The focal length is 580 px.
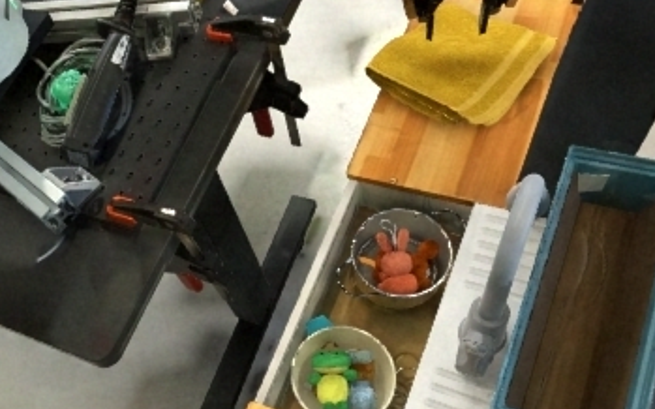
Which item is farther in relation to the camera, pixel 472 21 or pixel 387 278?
pixel 472 21

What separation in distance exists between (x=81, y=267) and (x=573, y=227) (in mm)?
498

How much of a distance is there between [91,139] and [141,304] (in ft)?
0.641

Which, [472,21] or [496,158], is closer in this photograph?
[496,158]

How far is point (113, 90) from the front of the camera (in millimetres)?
655

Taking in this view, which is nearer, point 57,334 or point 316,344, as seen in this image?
point 57,334

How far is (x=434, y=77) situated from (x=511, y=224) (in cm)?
39.7

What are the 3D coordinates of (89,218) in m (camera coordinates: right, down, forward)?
(-0.270, 0.015, 0.624)

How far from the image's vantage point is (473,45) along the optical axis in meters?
0.861

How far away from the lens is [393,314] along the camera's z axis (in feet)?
2.607

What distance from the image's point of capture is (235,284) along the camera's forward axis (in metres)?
1.015

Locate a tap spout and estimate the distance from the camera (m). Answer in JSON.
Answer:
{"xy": [492, 302], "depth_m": 0.571}

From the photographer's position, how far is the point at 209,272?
2.155ft

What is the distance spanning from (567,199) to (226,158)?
3.633 feet

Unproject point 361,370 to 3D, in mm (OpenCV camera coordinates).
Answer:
(38, 202, 707)

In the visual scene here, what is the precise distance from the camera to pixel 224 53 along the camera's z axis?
0.717 metres

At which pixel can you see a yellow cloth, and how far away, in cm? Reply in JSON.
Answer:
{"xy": [400, 68], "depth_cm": 85.1}

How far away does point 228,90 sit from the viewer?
703 mm

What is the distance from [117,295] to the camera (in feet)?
1.881
